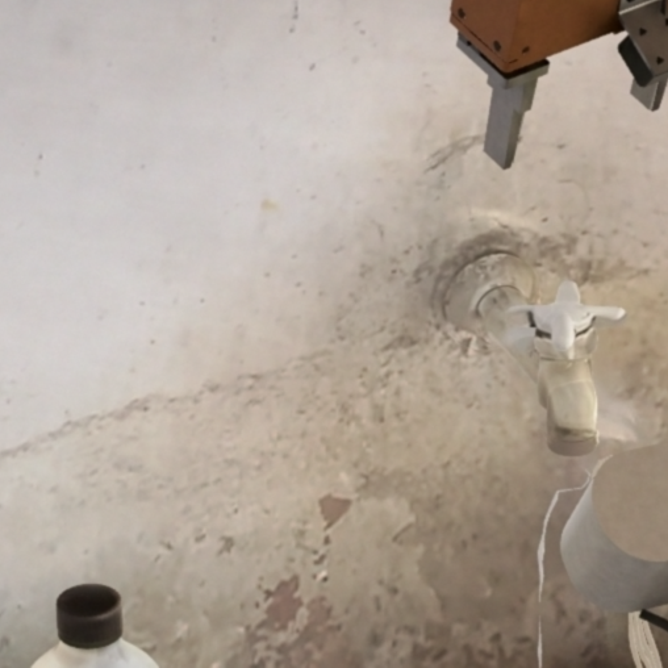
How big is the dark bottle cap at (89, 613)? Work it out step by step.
Physical size ≈ 3.2 cm
Opposite edges: (56, 613), (121, 613)
Size in the image = 121 − 56 = 65 px
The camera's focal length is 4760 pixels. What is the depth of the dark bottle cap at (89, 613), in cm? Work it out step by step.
Depth = focal length × physical size / size in the image = 4760 × 3.2 / 65 = 234.3 cm
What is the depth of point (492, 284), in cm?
239.1
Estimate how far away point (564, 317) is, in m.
2.300
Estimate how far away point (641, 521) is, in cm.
160.2
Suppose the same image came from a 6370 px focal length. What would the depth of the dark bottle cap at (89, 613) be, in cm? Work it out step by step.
Depth = focal length × physical size / size in the image = 6370 × 3.2 / 65 = 313.6 cm
